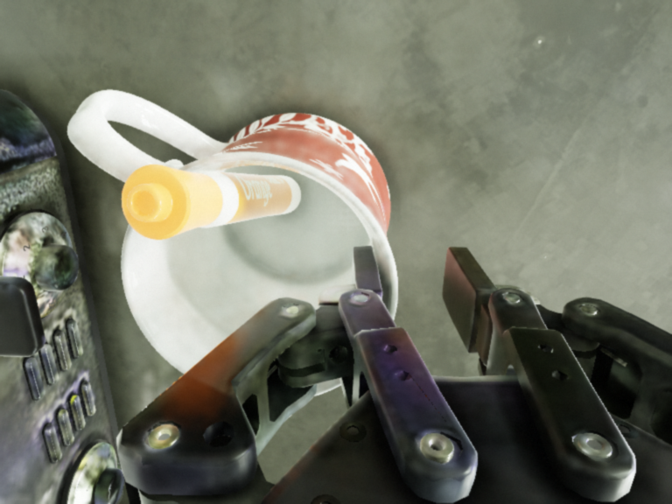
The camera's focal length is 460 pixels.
| pixel <422, 73> range from camera | 20.8cm. |
| lens-to-pixel <333, 117> distance | 21.9cm. |
| closer to camera (the orange pen seen at <283, 192> vs pixel <542, 189>) | The orange pen seen at <283, 192>. |
| front-most of pixel <498, 328>, pixel <99, 354> | Pixel <498, 328>. |
| deeper object, pixel <553, 429> vs pixel <238, 178> | Pixel <238, 178>. |
